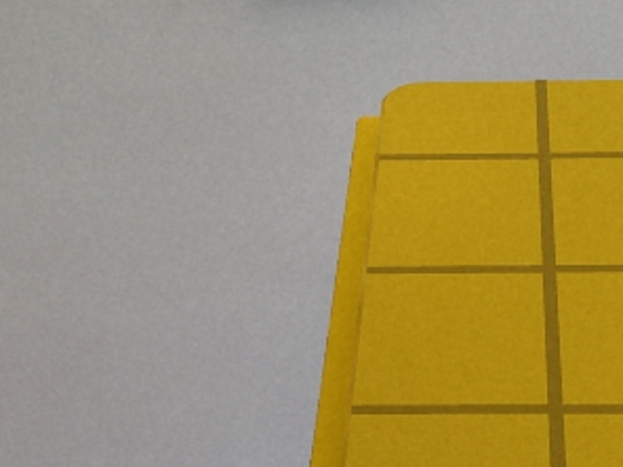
Estimate, in the real 3D scene, the distance from the spot at pixel [569, 240] to the spot at pixel [586, 449].
A: 13 millimeters B: 7 millimeters C: 44 millimeters D: 24 millimeters
Answer:
D
How far is the spot at pixel [586, 449] from where the picture was taken?
A: 228 millimeters B: 113 millimeters
Answer:
B
Guess how far the spot at pixel [215, 1] is from the lens.
A: 343 millimeters B: 189 millimeters
Answer:
A
distance the spot at pixel [552, 373] and the spot at pixel [316, 83]
A: 197 millimeters B: 669 millimeters C: 363 millimeters D: 1234 millimeters
Answer:
A
Please determine whether the spot at pixel [569, 240] is closer to the camera than the spot at pixel [360, 139].
A: Yes B: No
Answer:
A
is the spot at pixel [552, 373] more distant from the lens than the spot at pixel [316, 83]
A: Yes B: No
Answer:
B
How far does the camera sit from the spot at pixel [123, 367]?
A: 246 millimeters B: 413 millimeters
Answer:
A
How far is the spot at pixel [123, 367] from the spot at pixel [360, 139]?
A: 64 millimeters B: 98 millimeters C: 42 millimeters
Answer:
B
